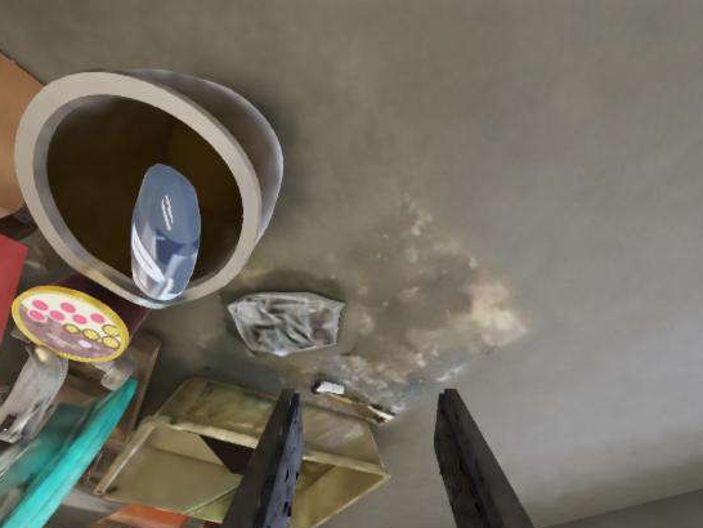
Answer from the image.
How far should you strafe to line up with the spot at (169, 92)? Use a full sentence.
The left/right gap between the gripper fingers and the spot at (169, 92) measures 18.2cm left.
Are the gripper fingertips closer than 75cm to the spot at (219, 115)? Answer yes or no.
yes
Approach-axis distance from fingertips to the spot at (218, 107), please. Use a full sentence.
Looking down the gripper's axis, the fingertips are behind the spot at (218, 107) by 28.0cm.
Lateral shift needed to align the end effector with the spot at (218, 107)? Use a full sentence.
For the fingers to line up with the spot at (218, 107), the hand should shift 15.4cm left.
